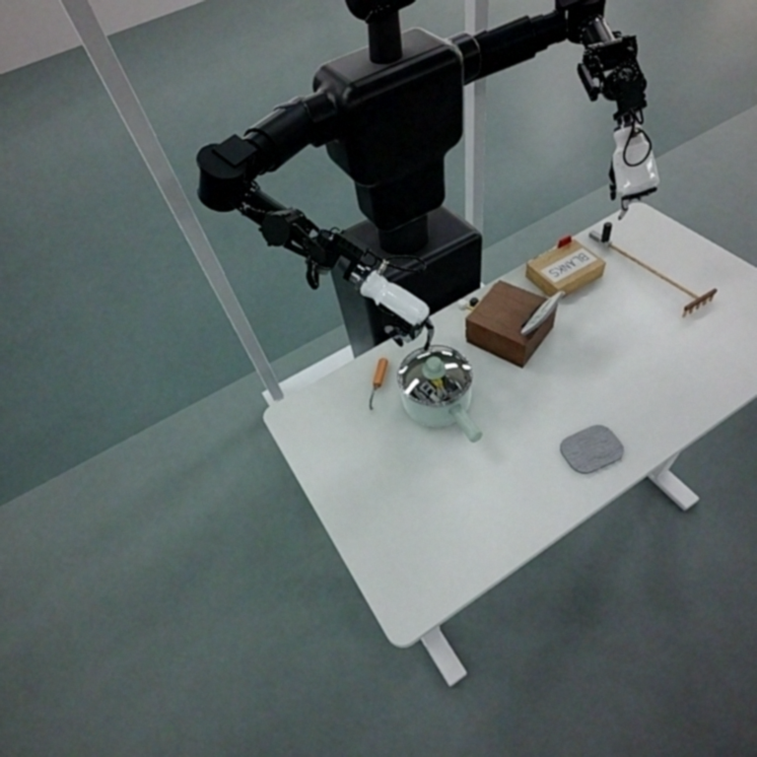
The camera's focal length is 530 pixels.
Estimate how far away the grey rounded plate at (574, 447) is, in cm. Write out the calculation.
Actual size ~ 11.8 cm
Opposite edges: (565, 461), (616, 437)
Apparent size = sqrt((616 - 565)**2 + (461 - 437)**2) = 56 px
Distance from the camera = focal length * actual size / apparent size = 530 * 11.8 / 56 = 111.7 cm
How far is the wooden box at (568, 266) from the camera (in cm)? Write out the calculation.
Actual size ~ 15.9 cm
Opposite edges: (539, 287), (590, 251)
Apparent size = sqrt((590 - 539)**2 + (287 - 251)**2) = 62 px
Distance from the camera = focal length * actual size / apparent size = 530 * 15.9 / 62 = 135.9 cm
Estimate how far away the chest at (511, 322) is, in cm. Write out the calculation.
Actual size ~ 21.1 cm
Opposite edges: (462, 299), (544, 338)
Apparent size = sqrt((544 - 462)**2 + (338 - 299)**2) = 91 px
Distance from the camera = focal length * actual size / apparent size = 530 * 21.1 / 91 = 122.9 cm
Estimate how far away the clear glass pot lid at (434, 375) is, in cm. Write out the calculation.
Actual size ~ 15.4 cm
Opposite edges: (398, 375), (472, 375)
Apparent size = 472 - 398 = 74 px
Distance from the camera = focal length * actual size / apparent size = 530 * 15.4 / 74 = 110.3 cm
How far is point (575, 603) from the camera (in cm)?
168.1
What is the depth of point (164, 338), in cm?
263.8
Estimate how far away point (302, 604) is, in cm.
179.3
